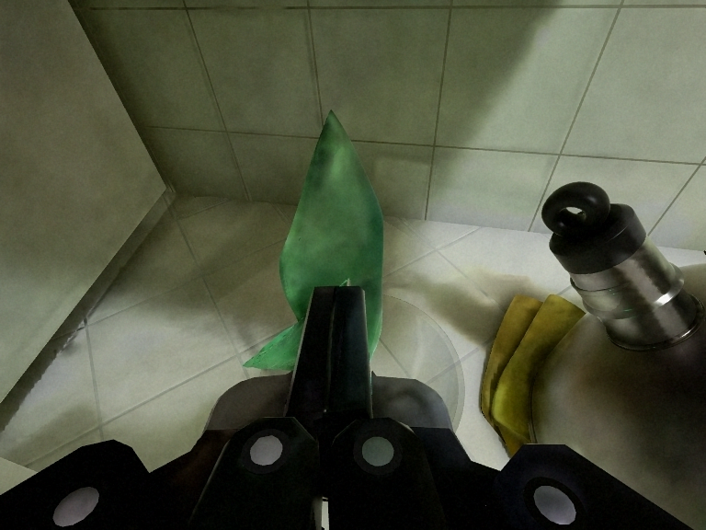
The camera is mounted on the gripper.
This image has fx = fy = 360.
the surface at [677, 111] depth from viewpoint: 0.279 metres
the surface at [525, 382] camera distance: 0.262 metres
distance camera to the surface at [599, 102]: 0.286 metres
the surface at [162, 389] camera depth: 0.292 metres
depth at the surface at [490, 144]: 0.331 metres
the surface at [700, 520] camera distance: 0.142 metres
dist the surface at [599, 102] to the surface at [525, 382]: 0.226 metres
